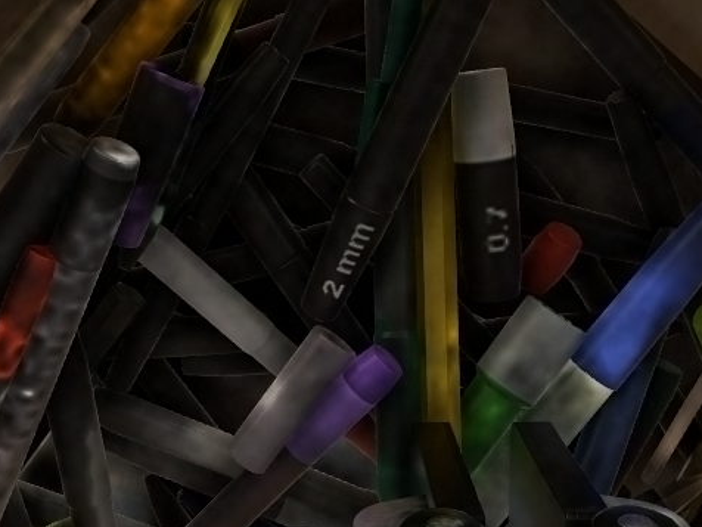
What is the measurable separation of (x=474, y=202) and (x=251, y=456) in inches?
2.55

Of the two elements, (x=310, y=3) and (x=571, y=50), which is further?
(x=571, y=50)

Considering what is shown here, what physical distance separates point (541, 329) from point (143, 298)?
0.259ft

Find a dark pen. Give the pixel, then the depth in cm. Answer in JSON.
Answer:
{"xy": [77, 417], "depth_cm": 15.8}

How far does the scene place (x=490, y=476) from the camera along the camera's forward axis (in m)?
0.178

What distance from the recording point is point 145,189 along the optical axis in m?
0.146

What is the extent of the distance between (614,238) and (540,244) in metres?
0.021

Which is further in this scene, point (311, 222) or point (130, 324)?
point (311, 222)

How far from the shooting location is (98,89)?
0.487 feet

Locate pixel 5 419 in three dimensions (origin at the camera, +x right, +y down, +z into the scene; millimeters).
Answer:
(-60, 27, 149)

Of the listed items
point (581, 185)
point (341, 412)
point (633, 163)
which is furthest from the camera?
point (581, 185)

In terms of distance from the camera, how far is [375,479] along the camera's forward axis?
0.219 metres

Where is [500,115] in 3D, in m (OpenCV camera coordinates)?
(0.028, -0.028, 0.169)

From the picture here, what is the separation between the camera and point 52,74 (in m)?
0.143

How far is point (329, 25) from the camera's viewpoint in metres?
0.181

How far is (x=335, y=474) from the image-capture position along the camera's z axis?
21.7 centimetres

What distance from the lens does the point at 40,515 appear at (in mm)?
197

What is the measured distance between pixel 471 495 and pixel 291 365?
0.152 feet
